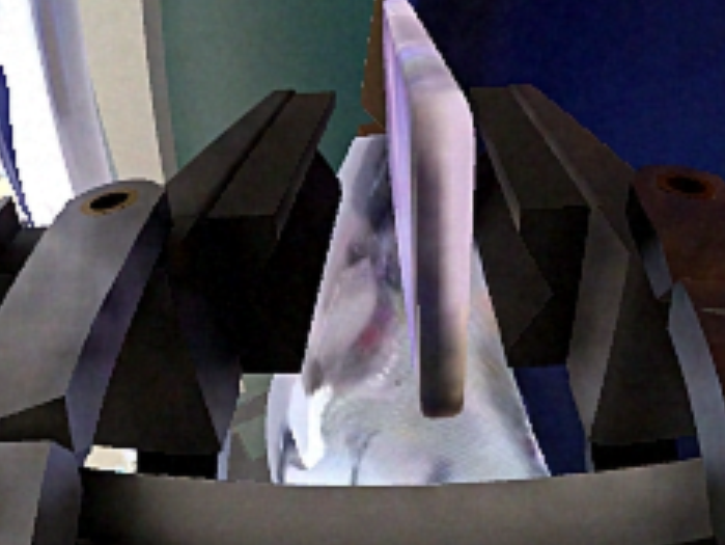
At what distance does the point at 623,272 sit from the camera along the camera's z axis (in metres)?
0.046

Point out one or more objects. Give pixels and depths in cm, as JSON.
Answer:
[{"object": "phone", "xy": [440, 244], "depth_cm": 10.0}]

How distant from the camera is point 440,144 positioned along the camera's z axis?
90mm

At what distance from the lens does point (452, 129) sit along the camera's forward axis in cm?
9.0

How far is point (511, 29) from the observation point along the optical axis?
0.554 feet

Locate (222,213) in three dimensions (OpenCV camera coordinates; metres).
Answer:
(-0.015, -0.006, 0.059)

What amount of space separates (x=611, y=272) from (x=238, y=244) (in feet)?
0.125

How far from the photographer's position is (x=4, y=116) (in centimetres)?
24.5

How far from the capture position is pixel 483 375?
28.7cm

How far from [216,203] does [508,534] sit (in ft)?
0.156

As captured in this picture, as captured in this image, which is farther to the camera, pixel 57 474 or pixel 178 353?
pixel 178 353

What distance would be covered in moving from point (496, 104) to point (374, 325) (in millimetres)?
242

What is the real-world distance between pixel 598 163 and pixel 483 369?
0.768 feet

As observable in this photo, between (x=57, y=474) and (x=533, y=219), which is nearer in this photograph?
(x=57, y=474)

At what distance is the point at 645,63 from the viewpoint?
131 millimetres

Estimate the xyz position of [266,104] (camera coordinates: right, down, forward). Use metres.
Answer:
(-0.017, -0.029, 0.095)

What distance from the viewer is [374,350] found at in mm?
325

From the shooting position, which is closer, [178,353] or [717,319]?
[717,319]
